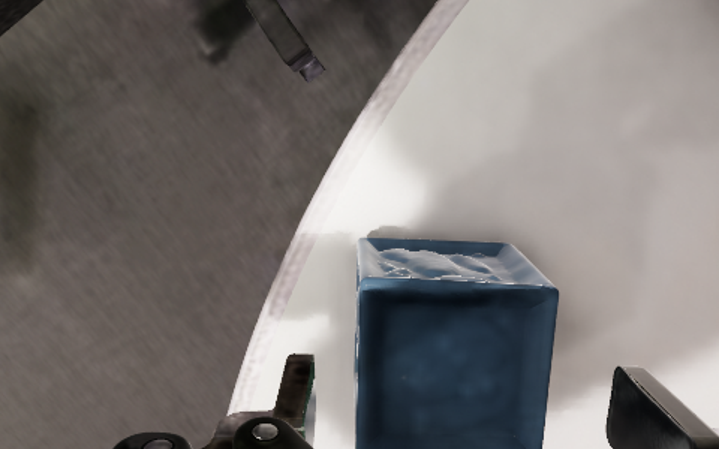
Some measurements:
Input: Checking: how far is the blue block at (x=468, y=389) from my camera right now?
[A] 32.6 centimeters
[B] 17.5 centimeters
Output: [B]
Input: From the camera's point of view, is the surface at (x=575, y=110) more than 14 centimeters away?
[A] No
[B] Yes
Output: [B]
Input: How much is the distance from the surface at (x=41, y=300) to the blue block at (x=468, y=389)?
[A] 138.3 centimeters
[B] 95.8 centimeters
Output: [A]
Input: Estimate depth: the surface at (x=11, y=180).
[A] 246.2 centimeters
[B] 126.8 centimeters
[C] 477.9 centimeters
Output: [B]
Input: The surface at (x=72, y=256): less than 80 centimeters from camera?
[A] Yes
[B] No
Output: [B]
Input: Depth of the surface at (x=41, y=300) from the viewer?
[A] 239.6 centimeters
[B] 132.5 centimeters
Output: [B]
